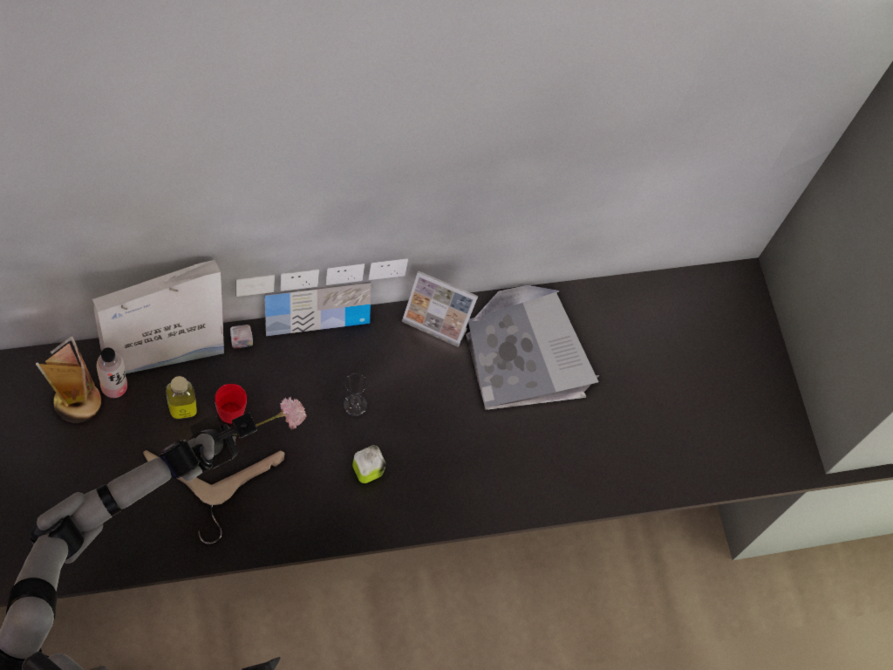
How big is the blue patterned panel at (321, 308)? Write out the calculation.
Physical size ≈ 24.9 cm
Edges: (265, 315), (370, 302)
Size in the image = √((370 − 265)² + (315 − 302)²) = 106 px
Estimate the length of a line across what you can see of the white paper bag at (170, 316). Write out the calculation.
Physical size ≈ 27.8 cm
Edges: (97, 331), (222, 306)
Size in the image = √((222 − 97)² + (331 − 306)²) = 127 px
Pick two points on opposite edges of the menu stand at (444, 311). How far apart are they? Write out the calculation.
Physical size ≈ 14.8 cm
Edges: (409, 297), (468, 321)
Size in the image = √((468 − 409)² + (321 − 297)²) = 64 px
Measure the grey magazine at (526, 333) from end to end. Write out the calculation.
Physical size ≈ 29.9 cm
Edges: (514, 287), (544, 402)
Size in the image = √((544 − 514)² + (402 − 287)²) = 119 px
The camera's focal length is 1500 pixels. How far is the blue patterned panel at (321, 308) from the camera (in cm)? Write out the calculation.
Distance = focal length × physical size ÷ size in the image = 1500 × 24.9 ÷ 106 = 352.4 cm
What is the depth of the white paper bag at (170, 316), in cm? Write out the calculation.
Distance = focal length × physical size ÷ size in the image = 1500 × 27.8 ÷ 127 = 328.3 cm
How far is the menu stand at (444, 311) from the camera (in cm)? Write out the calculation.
Distance = focal length × physical size ÷ size in the image = 1500 × 14.8 ÷ 64 = 346.9 cm
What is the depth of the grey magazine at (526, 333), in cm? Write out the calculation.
Distance = focal length × physical size ÷ size in the image = 1500 × 29.9 ÷ 119 = 376.9 cm
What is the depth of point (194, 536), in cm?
332.5
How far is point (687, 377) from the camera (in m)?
3.638
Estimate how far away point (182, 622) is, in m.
3.991
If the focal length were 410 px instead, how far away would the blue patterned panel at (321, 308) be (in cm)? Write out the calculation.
Distance = focal length × physical size ÷ size in the image = 410 × 24.9 ÷ 106 = 96.3 cm
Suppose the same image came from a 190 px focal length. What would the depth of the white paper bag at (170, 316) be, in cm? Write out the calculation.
Distance = focal length × physical size ÷ size in the image = 190 × 27.8 ÷ 127 = 41.6 cm
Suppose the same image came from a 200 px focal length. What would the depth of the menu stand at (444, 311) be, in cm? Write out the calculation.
Distance = focal length × physical size ÷ size in the image = 200 × 14.8 ÷ 64 = 46.2 cm
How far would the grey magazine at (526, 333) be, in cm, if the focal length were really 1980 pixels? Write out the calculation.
Distance = focal length × physical size ÷ size in the image = 1980 × 29.9 ÷ 119 = 497.5 cm
